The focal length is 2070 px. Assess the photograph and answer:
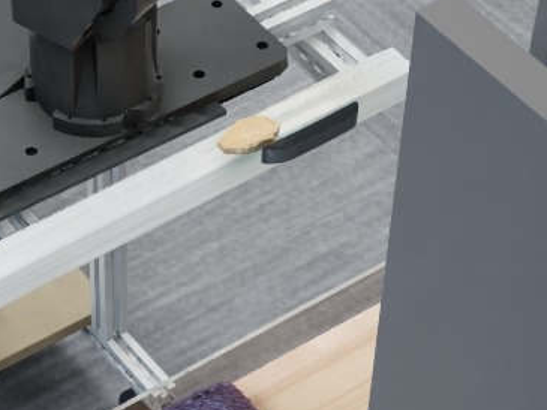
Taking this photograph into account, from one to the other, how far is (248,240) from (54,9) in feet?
2.610

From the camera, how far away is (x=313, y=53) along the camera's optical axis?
1.119 meters

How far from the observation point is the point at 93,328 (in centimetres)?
155.5

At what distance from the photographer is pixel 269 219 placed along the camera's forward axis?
175.2cm

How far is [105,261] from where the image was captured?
148.5 centimetres

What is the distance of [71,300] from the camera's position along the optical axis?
155.9 cm

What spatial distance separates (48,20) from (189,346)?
0.719 meters

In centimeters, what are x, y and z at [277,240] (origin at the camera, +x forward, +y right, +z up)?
(173.5, 0.4, -3.0)

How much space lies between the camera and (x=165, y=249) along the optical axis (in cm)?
172.2

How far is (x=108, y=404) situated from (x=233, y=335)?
0.397 ft

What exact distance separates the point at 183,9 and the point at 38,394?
59.3 cm

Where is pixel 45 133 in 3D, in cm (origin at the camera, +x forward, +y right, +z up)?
(101.5, -11.2, 3.5)

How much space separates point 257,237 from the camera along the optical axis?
5.697 ft

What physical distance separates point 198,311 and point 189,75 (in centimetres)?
64.3

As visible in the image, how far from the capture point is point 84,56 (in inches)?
38.93

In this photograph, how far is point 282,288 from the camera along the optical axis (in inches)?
66.81

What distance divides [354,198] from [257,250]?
0.106 metres

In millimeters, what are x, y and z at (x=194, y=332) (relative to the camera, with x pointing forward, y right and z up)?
(1658, -64, -103)
